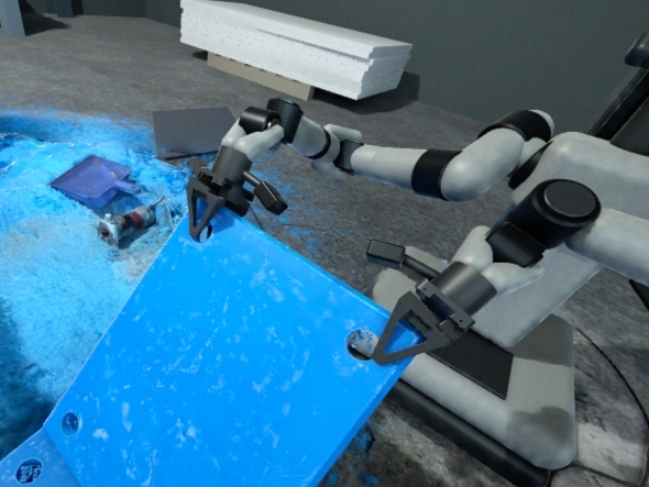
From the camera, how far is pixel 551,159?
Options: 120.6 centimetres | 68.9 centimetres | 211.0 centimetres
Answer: 68.9 centimetres
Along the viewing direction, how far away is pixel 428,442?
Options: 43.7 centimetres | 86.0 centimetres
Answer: 86.0 centimetres
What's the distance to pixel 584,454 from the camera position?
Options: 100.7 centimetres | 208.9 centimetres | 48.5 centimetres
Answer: 100.7 centimetres
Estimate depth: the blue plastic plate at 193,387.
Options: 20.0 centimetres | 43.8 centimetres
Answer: 43.8 centimetres
